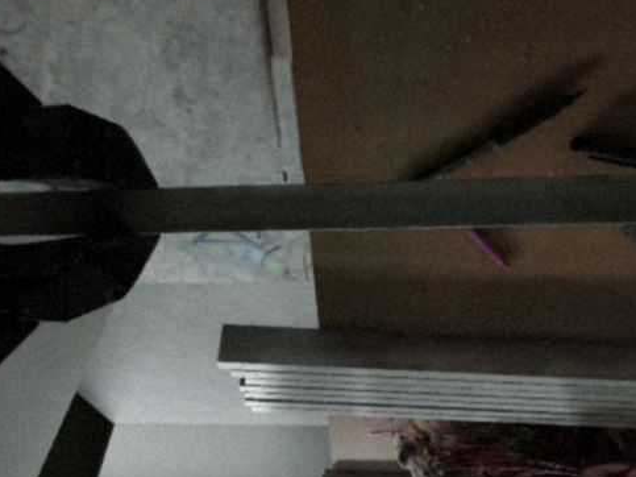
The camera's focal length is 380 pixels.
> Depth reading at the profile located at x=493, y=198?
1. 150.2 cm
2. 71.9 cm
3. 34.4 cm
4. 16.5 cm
4
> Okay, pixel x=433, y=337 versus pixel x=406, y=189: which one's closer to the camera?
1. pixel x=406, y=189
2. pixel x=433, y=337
1
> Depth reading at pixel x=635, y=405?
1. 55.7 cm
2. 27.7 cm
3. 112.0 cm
1
